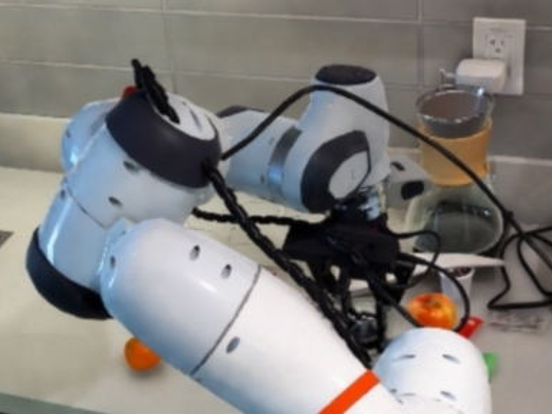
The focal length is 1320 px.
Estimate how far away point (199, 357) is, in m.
1.058
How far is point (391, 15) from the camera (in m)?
1.908
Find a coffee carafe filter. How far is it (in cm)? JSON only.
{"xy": [473, 111], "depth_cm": 185.1}
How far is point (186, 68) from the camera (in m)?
2.117
